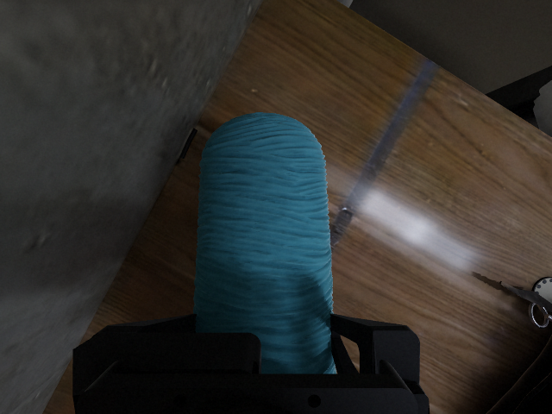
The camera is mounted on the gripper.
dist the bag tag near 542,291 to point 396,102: 32.2 centimetres
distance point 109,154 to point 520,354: 55.1 centimetres
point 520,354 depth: 32.7 centimetres
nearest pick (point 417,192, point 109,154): Point 109,154
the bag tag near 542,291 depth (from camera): 31.6 centimetres
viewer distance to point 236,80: 29.0 centimetres
